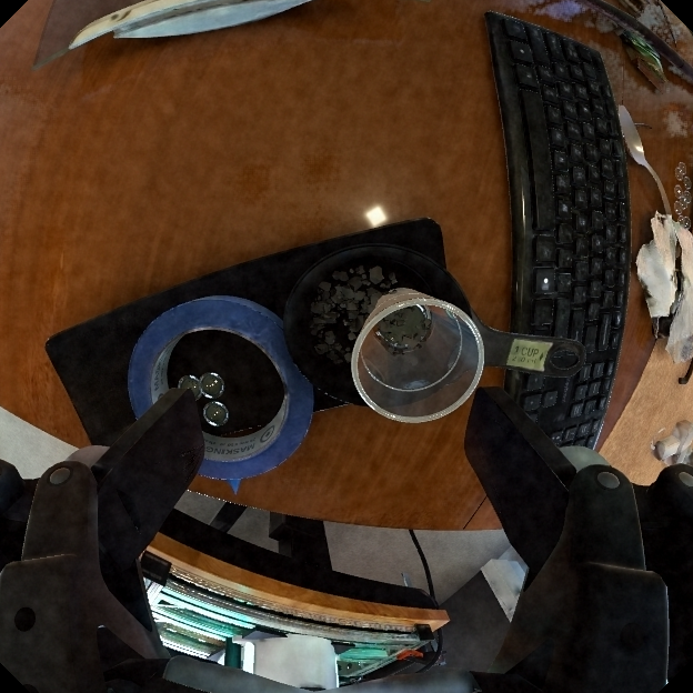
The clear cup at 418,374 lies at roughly 0.151 metres from the camera.
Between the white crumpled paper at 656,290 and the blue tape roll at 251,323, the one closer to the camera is the blue tape roll.
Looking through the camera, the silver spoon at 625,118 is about 0.172 metres away.
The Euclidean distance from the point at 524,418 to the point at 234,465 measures 0.163 metres.
